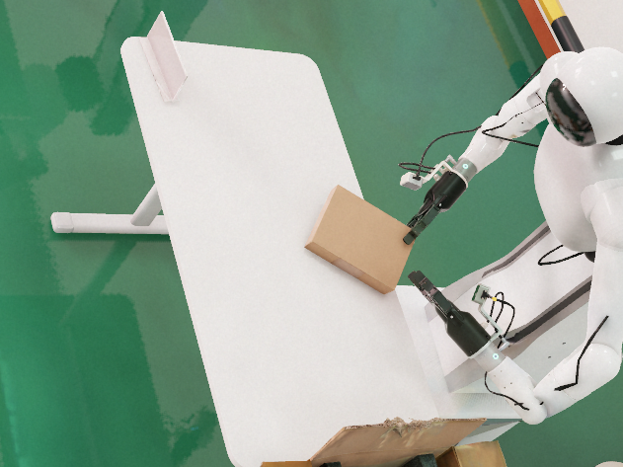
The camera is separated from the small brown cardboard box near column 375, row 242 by 309 centimetres.
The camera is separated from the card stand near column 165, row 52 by 312 centimetres.
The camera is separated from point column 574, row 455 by 413 centimetres.
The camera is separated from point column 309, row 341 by 292 centimetres.
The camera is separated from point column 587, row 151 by 274 centimetres.
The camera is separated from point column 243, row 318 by 286 centimetres.
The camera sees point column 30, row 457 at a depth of 316 centimetres.
